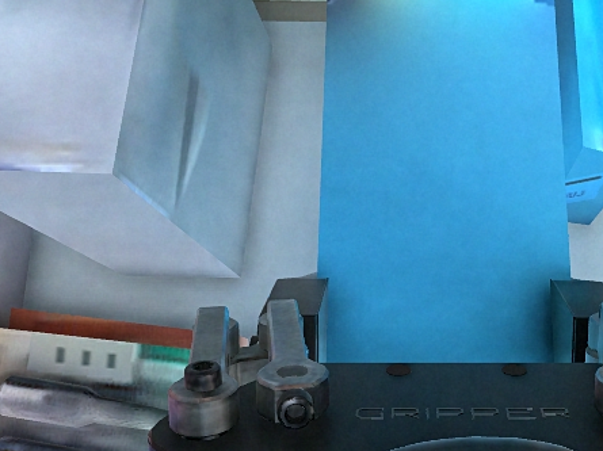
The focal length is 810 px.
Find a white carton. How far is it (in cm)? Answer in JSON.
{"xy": [99, 127], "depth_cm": 21.7}
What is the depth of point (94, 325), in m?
0.317
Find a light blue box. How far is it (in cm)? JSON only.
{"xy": [423, 30], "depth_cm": 22.4}
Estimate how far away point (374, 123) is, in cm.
21.5
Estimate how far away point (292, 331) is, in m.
0.141
